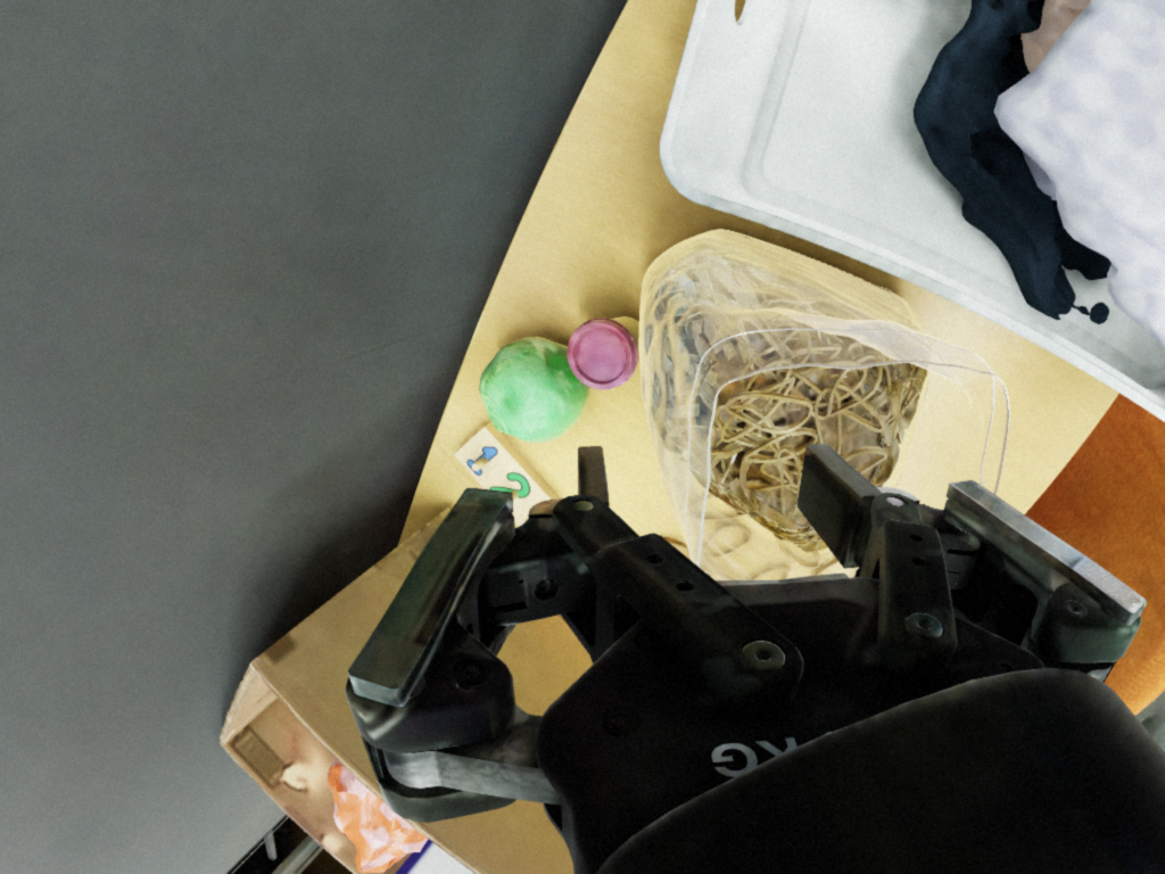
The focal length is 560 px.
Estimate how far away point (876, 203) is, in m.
0.307
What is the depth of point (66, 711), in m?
0.253
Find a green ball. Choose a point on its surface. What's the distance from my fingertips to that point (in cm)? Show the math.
Where the fingertips would meet: at (703, 467), depth ≈ 17.0 cm
Green ball: at (525, 402), depth ≈ 38.9 cm
Ahead = object depth - fingertip depth = 38.9 - 17.0 = 21.9 cm
Right of the fingertips ≈ -7.7 cm
Down from the fingertips ≈ -3.4 cm
Total distance = √(ahead² + right² + down²) = √(21.9² + (-7.7)² + (-3.4)²) = 23.5 cm
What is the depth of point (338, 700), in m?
0.349
